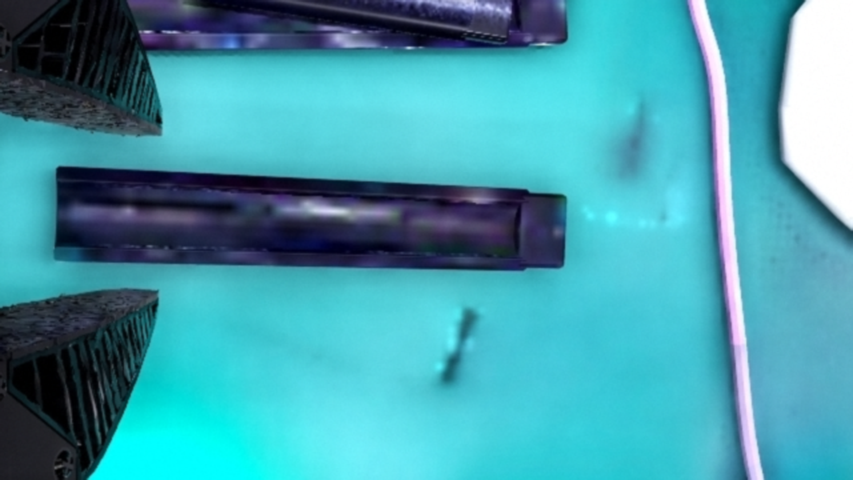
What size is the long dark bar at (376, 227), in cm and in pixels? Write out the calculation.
Real size ~ 12.9 cm
Opposite edges: (56, 213), (564, 236)
Size in the image = sqrt((564 - 56)**2 + (236 - 213)**2) = 509 px
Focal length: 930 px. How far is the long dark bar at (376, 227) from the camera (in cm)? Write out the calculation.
Depth = focal length * real size / size in the image = 930 * 12.9 / 509 = 23.6 cm
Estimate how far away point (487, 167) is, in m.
0.255
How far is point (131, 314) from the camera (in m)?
0.178
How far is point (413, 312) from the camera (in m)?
0.251
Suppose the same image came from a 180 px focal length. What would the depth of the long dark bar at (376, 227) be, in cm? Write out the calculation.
Depth = focal length * real size / size in the image = 180 * 12.9 / 509 = 4.6 cm
